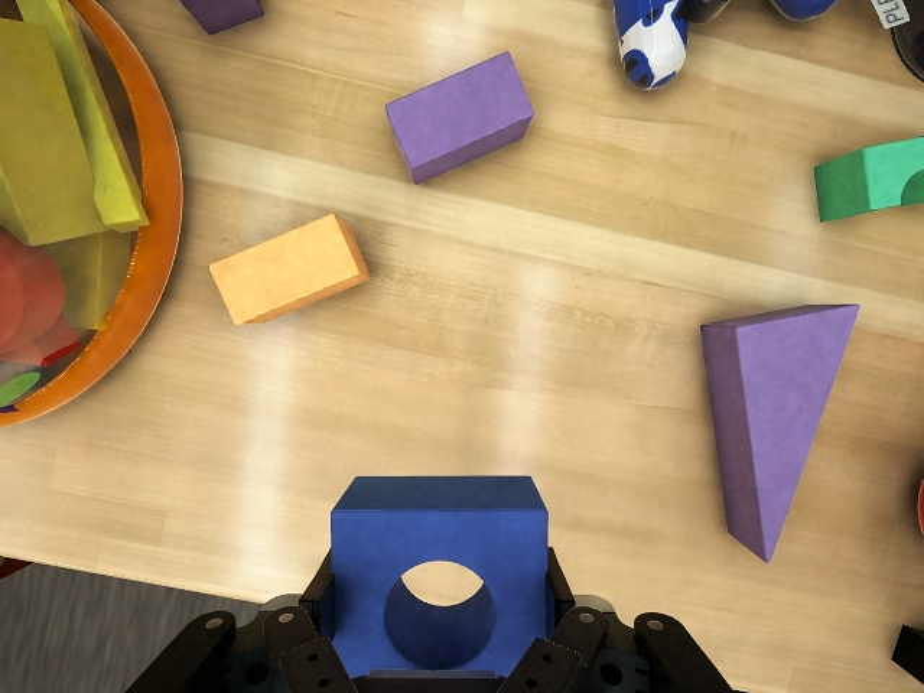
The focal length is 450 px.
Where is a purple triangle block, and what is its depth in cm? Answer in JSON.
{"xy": [783, 361], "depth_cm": 26.3}
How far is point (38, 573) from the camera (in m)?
1.306
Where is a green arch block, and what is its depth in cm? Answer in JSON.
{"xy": [848, 189], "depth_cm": 27.2}
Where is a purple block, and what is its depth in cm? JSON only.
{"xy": [468, 98], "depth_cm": 24.8}
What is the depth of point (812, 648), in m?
0.320
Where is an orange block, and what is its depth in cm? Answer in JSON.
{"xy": [288, 270], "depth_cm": 24.7}
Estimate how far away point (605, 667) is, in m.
0.129
